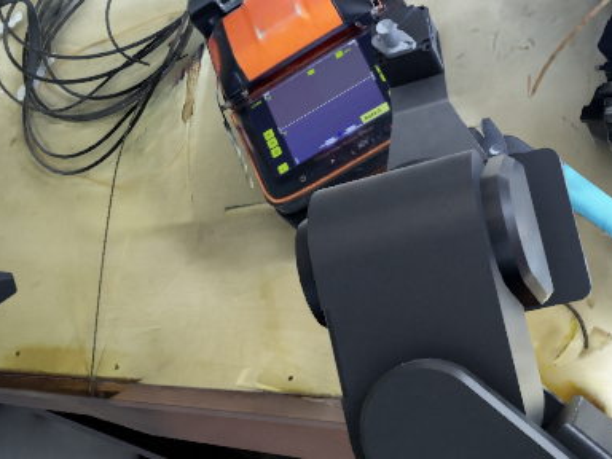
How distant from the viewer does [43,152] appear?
2.854ft

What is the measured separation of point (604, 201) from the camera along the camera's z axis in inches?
18.81

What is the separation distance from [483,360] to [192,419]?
54.2cm

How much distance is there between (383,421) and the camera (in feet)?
0.940

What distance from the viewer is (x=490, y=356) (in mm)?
288

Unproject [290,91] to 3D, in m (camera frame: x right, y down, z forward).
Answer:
(-0.011, -0.098, 0.662)

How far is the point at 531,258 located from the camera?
1.038 ft

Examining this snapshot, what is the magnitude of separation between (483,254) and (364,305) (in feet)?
0.137

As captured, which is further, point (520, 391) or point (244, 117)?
point (244, 117)

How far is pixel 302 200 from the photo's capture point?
63.4 cm

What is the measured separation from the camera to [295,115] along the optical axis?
0.655 meters

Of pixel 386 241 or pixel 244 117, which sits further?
pixel 244 117

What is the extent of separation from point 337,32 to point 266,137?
8.8cm

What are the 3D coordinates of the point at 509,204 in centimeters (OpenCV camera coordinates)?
(6.5, -0.8, 29.9)

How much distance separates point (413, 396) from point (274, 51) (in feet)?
1.337

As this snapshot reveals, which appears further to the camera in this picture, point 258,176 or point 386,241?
point 258,176

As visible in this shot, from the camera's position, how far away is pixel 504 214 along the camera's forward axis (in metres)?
0.297

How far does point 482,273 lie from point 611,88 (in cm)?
35.0

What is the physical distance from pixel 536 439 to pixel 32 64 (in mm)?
750

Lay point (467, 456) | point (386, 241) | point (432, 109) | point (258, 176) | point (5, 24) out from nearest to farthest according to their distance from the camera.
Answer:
1. point (467, 456)
2. point (386, 241)
3. point (432, 109)
4. point (258, 176)
5. point (5, 24)

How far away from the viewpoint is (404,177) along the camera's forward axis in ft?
1.018

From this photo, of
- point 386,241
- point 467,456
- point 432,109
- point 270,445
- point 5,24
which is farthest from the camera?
point 5,24

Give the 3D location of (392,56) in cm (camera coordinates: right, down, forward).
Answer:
(3.7, -7.3, 39.5)
